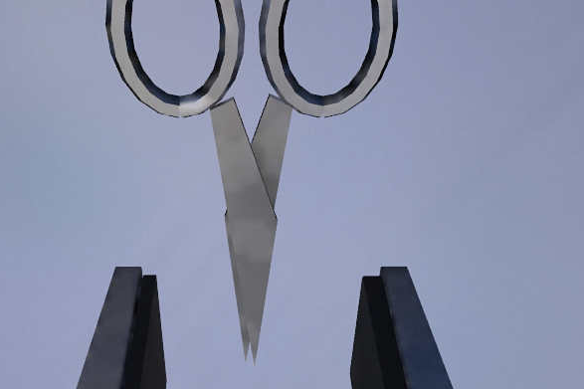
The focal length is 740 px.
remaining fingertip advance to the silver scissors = 1 inch
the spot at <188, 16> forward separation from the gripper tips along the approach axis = 1 inch
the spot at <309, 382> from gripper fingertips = 2 inches
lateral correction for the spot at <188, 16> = left
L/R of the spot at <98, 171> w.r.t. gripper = left
